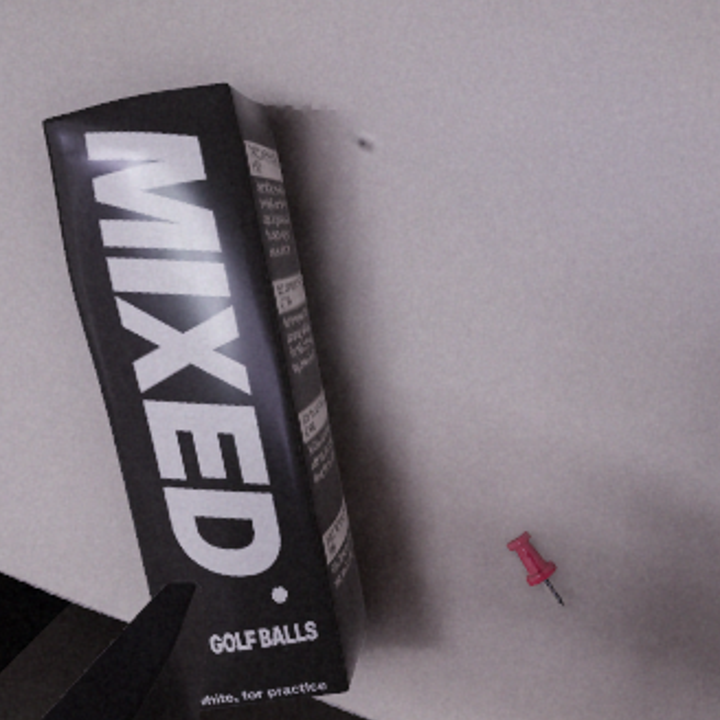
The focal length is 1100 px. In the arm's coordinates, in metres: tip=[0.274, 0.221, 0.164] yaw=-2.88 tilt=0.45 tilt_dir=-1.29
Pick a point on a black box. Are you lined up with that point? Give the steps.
Black box: at (198, 501)
Going straight down, the gripper lands at: (502, 417)
Error right in the image ≈ -0.067 m
Error up in the image ≈ -0.011 m
Image right, in the arm's axes = (cos(yaw), sin(yaw)) = (cos(-2.88), sin(-2.88)) = (-0.966, -0.259)
Image up, in the arm's axes = (-sin(yaw), cos(yaw)) = (0.259, -0.966)
Move = error right × image right + error up × image up = -0.067 × (-0.966, -0.259) + (-0.011) × (0.259, -0.966) = (0.062, 0.028) m
Target = tip + move = (0.274, 0.221) + (0.062, 0.028) = (0.336, 0.249) m
Length of the move = √(0.062² + 0.028²) = 0.068 m
Lined up (within 0.02 m)? 0.068 ≥ 0.02, so no
